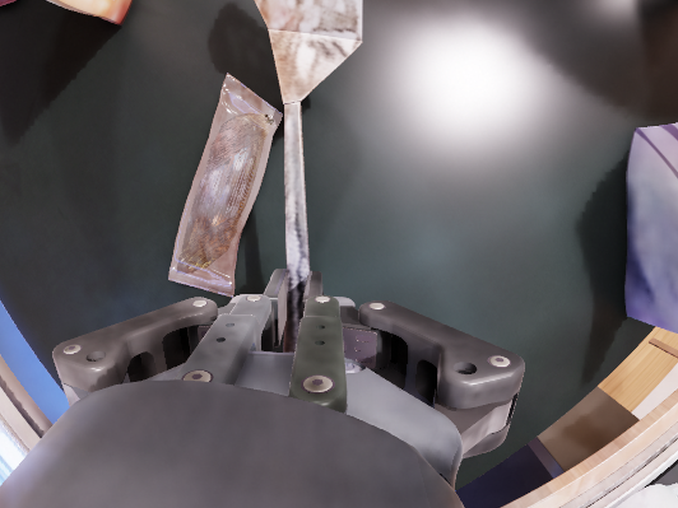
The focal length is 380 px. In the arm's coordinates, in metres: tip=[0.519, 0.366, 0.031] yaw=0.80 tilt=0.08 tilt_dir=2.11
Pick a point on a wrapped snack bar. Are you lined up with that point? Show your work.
Wrapped snack bar: pixel (244, 131)
Going straight down, the gripper lands at: (305, 265)
Offset right in the image ≈ -0.033 m
Offset up in the image ≈ 0.082 m
Image right, in the arm's axes = (cos(yaw), sin(yaw)) = (cos(0.80), sin(0.80)) = (0.697, 0.717)
Image up, in the arm's axes = (-sin(yaw), cos(yaw)) = (-0.717, 0.697)
Move = offset right × image right + offset up × image up = -0.033 × (0.697, 0.717) + 0.082 × (-0.717, 0.697) = (-0.082, 0.033) m
New position = tip + move = (0.519, 0.366) + (-0.082, 0.033) = (0.437, 0.399) m
Length of the move = √((-0.082)² + 0.033²) = 0.088 m
Lined up (within 0.02 m)? 0.088 ≥ 0.02, so no
